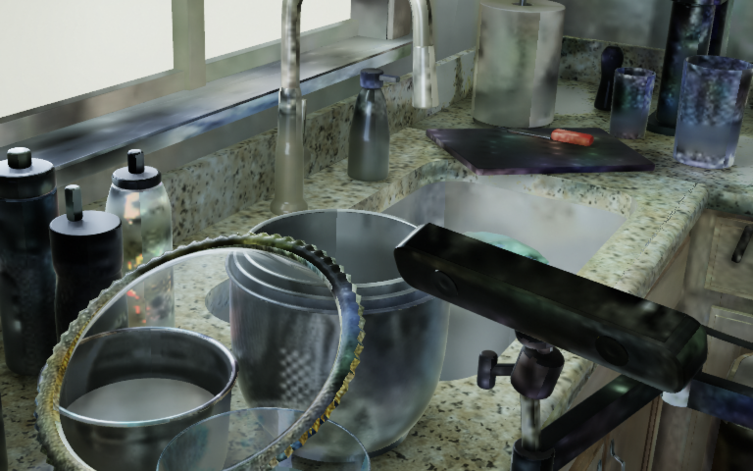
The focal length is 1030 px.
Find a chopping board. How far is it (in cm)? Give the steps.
Position in the image: (496, 159)
Edges: (448, 152), (635, 150)
Size in the image = √((635 - 448)² + (152 - 150)²) = 187 px
Real size ≈ 35.9 cm
Depth = focal length × real size / size in the image = 1030 × 35.9 / 187 = 197.7 cm
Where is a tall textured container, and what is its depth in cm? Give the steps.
Position in the image: (703, 98)
Edges: (706, 168), (719, 56)
Size in the image = √((719 - 706)² + (168 - 56)²) = 113 px
Real size ≈ 22.0 cm
Depth = focal length × real size / size in the image = 1030 × 22.0 / 113 = 200.5 cm
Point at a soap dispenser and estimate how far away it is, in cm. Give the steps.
Position in the image: (374, 133)
Edges: (365, 181), (378, 68)
Size in the image = √((378 - 365)² + (181 - 68)²) = 114 px
Real size ≈ 19.1 cm
Depth = focal length × real size / size in the image = 1030 × 19.1 / 114 = 172.6 cm
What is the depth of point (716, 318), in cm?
187.1
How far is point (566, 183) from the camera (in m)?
1.82
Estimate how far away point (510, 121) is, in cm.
205.3
